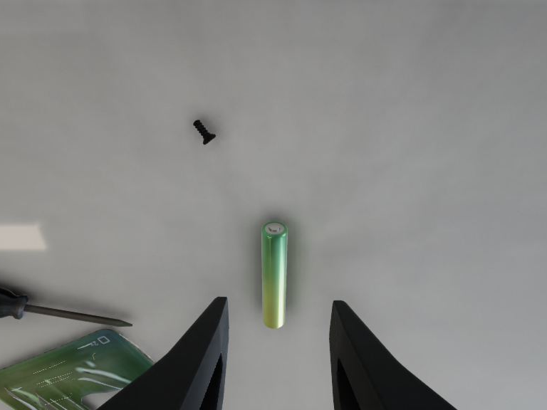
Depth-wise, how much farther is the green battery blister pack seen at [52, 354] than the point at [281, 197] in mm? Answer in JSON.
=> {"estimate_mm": 41}
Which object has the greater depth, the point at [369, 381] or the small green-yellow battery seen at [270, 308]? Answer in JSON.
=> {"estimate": "small green-yellow battery seen at [270, 308]"}
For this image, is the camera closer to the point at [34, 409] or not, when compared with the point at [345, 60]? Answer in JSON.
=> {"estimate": false}
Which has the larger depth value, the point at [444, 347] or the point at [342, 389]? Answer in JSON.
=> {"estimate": "point at [444, 347]"}
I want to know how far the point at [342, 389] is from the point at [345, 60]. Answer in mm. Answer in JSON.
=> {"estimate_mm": 79}
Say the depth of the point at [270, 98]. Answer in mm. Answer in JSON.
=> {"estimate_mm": 106}
